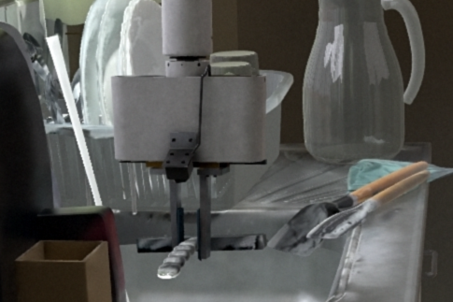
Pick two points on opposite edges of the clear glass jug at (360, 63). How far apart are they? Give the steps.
Physical span ≈ 16.6 cm
Opposite edges: (309, 57), (423, 71)
Span in the image = √((423 - 309)² + (71 - 57)²) = 115 px
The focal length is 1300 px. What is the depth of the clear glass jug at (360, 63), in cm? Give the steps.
Distance from the camera = focal length × physical span / span in the image = 1300 × 16.6 / 115 = 187.7 cm
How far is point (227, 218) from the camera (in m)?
1.649
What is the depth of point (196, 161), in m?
1.348
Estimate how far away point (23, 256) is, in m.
0.949
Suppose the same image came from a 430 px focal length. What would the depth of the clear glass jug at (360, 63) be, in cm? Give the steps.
Distance from the camera = focal length × physical span / span in the image = 430 × 16.6 / 115 = 62.1 cm
